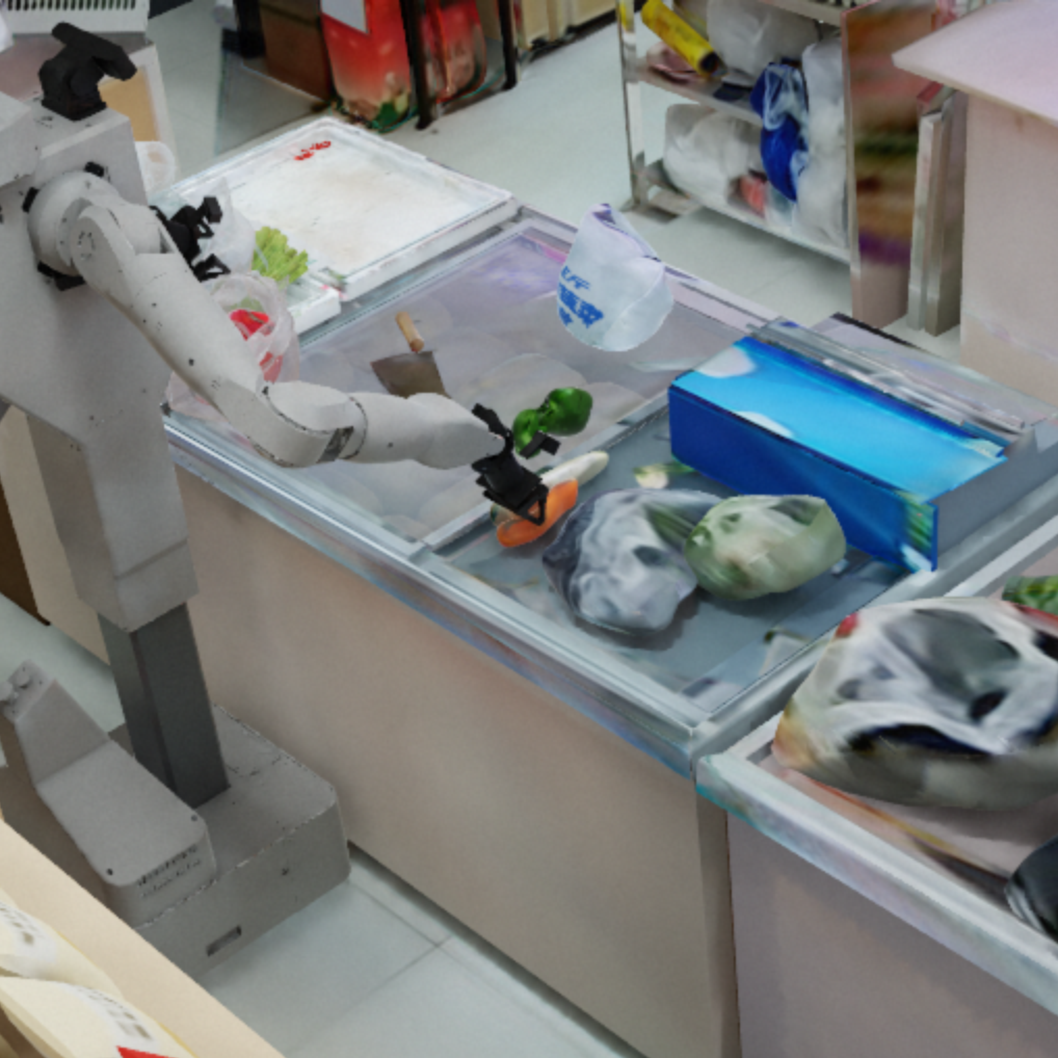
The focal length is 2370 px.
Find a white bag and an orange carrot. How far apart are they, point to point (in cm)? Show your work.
White bag: pixel (628, 300), depth: about 424.8 cm
Orange carrot: pixel (514, 537), depth: about 388.2 cm
Difference in the image plane: about 48.5 cm
Depth difference = 424.8 - 388.2 = 36.6 cm
Total distance = sqrt(difference in the image plane^2 + depth difference^2) = sqrt(48.5^2 + 36.6^2) = 60.8 cm
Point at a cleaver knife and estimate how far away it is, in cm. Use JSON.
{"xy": [408, 377], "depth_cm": 432.7}
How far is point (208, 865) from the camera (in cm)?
420.2
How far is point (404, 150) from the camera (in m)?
4.983
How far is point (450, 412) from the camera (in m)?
3.611
